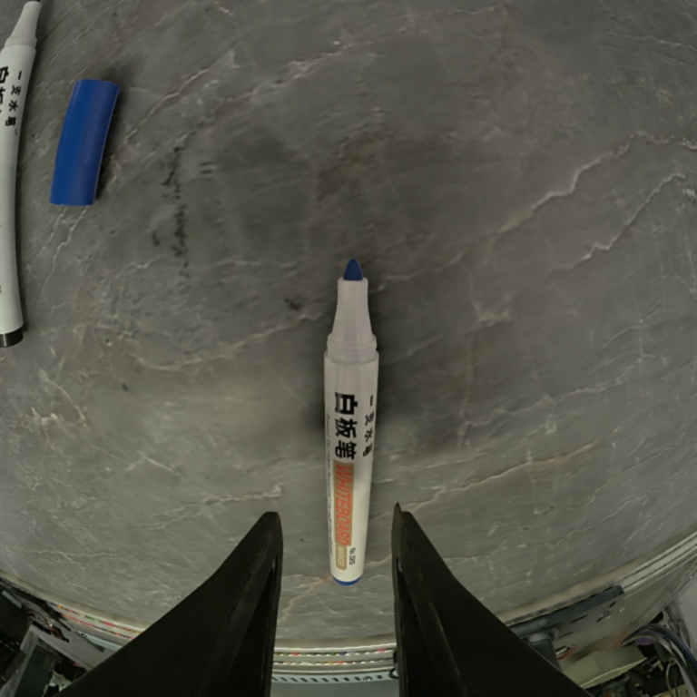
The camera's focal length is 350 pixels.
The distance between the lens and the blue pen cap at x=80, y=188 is sixty-five millimetres.
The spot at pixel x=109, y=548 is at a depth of one hundred forty-two millimetres.
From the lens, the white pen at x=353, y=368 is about eighty-one millimetres away.
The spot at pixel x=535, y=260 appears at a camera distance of eighty-five millimetres.
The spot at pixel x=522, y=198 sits seventy-eight millimetres from the camera.
